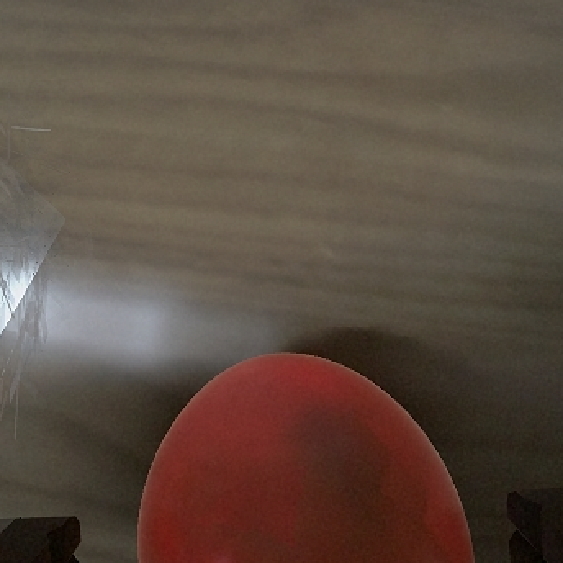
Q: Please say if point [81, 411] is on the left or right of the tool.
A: left
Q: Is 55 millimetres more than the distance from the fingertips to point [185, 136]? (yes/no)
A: no
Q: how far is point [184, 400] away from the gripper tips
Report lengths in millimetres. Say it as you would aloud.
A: forty-four millimetres
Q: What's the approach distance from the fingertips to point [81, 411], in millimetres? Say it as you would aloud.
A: thirty millimetres
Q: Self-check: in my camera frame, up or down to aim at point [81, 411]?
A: up
